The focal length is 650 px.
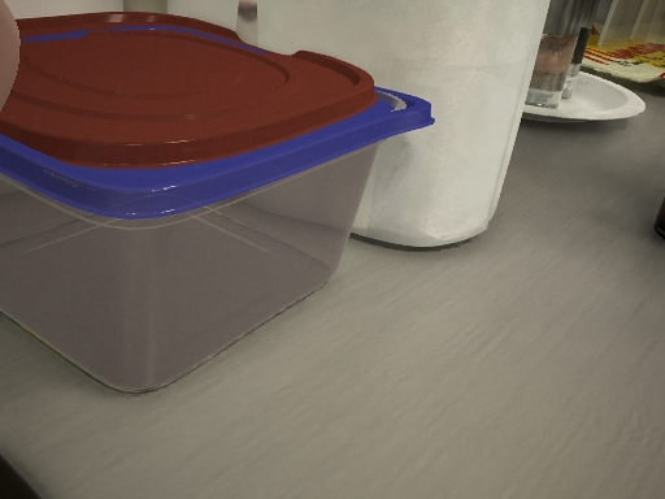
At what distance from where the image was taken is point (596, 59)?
0.888m

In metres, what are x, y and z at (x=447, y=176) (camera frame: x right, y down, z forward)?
(0.056, -0.036, 0.316)

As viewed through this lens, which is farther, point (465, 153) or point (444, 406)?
point (465, 153)

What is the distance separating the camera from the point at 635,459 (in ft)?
0.735

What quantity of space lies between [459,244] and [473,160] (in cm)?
5.3

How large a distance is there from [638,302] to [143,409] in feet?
0.782

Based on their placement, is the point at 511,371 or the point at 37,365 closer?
the point at 37,365

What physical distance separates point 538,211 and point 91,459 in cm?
30.3

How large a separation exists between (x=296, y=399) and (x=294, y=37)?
172 mm

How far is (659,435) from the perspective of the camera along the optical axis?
236 millimetres

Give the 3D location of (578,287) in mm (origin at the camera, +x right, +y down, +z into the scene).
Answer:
(123, 19, 326)

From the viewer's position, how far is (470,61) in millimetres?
289

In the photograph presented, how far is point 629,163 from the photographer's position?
51.2cm

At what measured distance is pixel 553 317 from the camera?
0.298 m

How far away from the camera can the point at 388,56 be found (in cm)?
29.3

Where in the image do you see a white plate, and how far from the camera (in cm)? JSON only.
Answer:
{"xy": [596, 103], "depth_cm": 65.4}

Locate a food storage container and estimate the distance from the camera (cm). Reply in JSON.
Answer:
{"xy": [101, 127], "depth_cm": 20.0}

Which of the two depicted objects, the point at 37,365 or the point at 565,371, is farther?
the point at 565,371

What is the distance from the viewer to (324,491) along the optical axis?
0.196m
